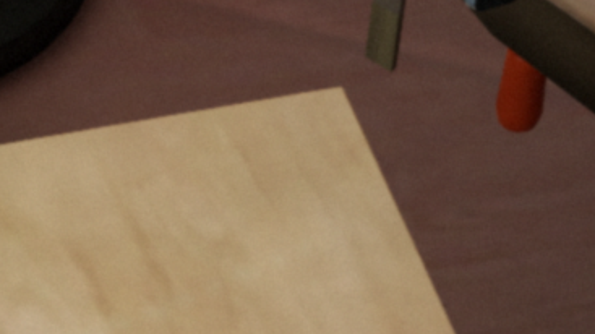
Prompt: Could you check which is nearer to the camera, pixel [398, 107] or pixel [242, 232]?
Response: pixel [242, 232]

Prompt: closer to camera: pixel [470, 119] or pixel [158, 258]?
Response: pixel [158, 258]

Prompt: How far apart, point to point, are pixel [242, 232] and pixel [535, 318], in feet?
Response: 3.3 ft

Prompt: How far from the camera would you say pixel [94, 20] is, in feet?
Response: 8.8 ft

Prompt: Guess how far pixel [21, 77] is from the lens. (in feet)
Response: 8.6 ft

